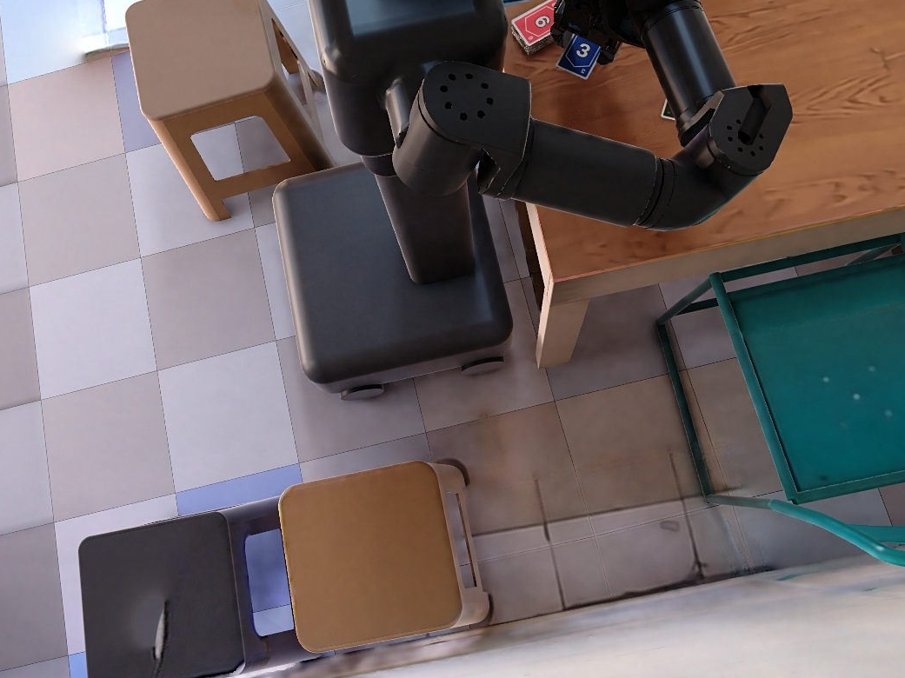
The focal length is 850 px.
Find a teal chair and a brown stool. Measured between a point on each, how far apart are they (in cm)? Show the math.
Teal chair: at (830, 336), depth ≈ 146.9 cm
Brown stool: at (395, 553), depth ≈ 142.8 cm
Gap in the image plane ≈ 83.5 cm
Depth gap = 146.9 - 142.8 = 4.1 cm
Straight-line distance = sqrt(gap in the image plane^2 + depth gap^2) = sqrt(83.5^2 + 4.1^2) = 83.6 cm
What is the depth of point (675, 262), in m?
1.319
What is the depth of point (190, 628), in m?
1.439
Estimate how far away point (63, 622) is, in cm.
193.4
